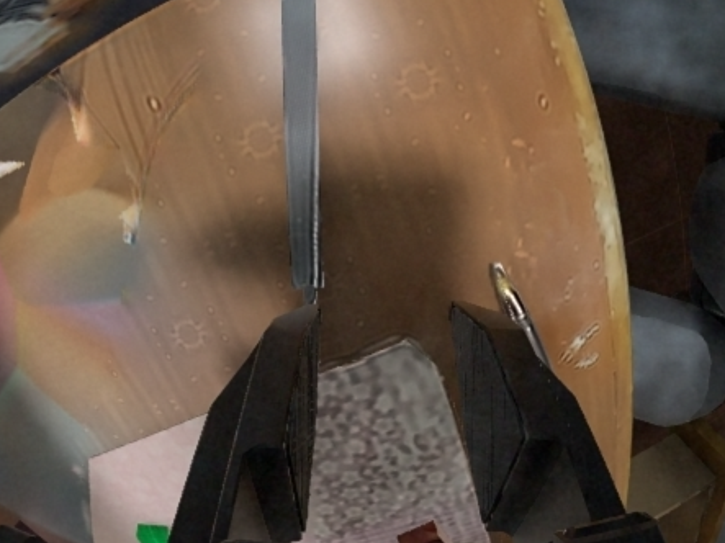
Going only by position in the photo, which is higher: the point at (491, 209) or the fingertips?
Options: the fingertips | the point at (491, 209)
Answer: the point at (491, 209)
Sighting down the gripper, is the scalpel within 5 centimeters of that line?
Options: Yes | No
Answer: Yes
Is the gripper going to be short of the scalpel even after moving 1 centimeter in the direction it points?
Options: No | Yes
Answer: Yes
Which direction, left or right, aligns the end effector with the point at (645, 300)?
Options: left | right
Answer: right
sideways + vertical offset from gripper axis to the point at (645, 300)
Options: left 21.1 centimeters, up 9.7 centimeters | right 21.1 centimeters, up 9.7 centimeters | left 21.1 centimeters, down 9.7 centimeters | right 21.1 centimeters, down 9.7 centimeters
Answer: right 21.1 centimeters, down 9.7 centimeters
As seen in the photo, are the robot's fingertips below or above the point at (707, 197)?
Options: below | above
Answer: below
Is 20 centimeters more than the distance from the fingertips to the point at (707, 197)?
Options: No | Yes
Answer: No
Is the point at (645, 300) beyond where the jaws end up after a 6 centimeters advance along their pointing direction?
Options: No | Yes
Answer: Yes
